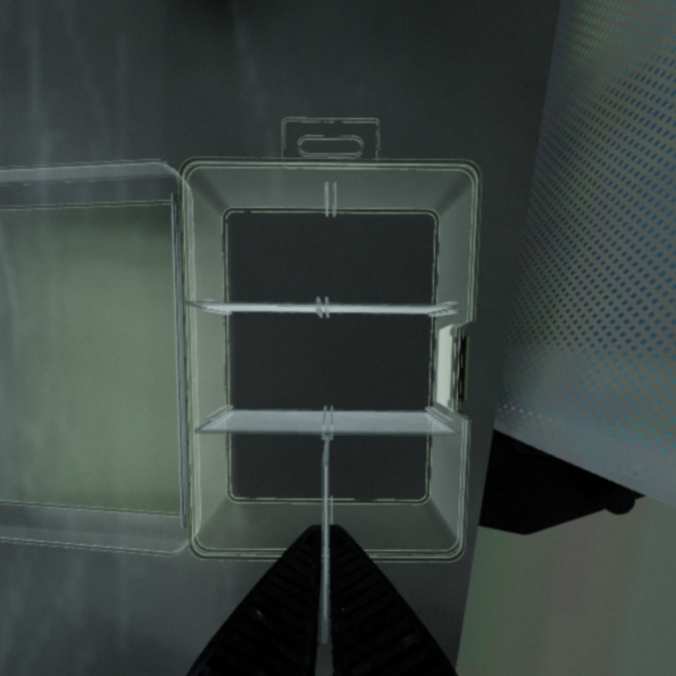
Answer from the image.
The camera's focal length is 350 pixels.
- Report the depth value at the point at column 151, row 118. Reply in plain English.
- The range from the camera to the point at column 151, row 118 is 187 millimeters.
- What distance is the clear short divider near column 324, row 586 from the camera at? Reply in plain English.
- The estimated depth of the clear short divider near column 324, row 586 from the camera is 93 millimeters.
- Please report the distance between the lens and the point at column 131, row 60. Reply in plain English.
- In this image, the depth of the point at column 131, row 60 is roughly 187 millimeters.
- Of the two, the clear long divider near column 282, row 419 and the point at column 340, row 570, which one is farther back? Reply in plain English.
- Between the clear long divider near column 282, row 419 and the point at column 340, row 570, the greater distance from the camera belongs to the clear long divider near column 282, row 419.
